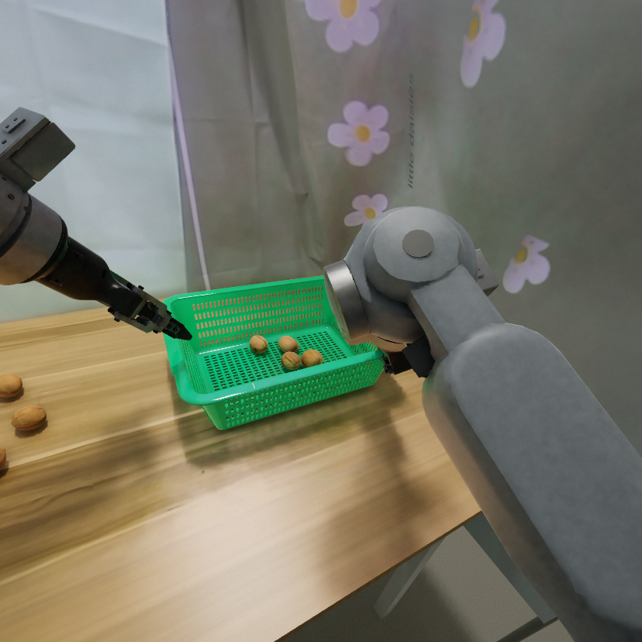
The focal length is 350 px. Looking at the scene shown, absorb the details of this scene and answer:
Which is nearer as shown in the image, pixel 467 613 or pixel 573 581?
pixel 573 581

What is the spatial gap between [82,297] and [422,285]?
12.50 inches

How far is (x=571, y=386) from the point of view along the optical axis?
6.95 inches

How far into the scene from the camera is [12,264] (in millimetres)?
280

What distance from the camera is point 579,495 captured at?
0.519 feet

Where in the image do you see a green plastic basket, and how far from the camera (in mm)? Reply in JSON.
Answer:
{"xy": [193, 369], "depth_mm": 526}

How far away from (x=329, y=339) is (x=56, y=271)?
465mm

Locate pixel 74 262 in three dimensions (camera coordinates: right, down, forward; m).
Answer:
(-0.214, -0.049, 0.326)

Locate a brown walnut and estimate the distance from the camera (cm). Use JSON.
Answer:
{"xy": [18, 419], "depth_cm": 46.6}

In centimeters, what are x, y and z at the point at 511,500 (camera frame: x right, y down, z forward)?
(9.7, 9.1, 16.8)

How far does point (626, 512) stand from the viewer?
153 millimetres

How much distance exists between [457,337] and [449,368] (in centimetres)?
1.9

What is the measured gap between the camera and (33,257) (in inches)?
11.30

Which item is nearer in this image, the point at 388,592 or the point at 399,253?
the point at 399,253

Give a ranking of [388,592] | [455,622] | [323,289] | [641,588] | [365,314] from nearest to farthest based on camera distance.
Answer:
[641,588]
[365,314]
[323,289]
[388,592]
[455,622]

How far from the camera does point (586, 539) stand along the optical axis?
0.15 m

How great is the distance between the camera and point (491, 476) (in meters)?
0.17

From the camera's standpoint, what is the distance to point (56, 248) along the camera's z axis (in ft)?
1.00
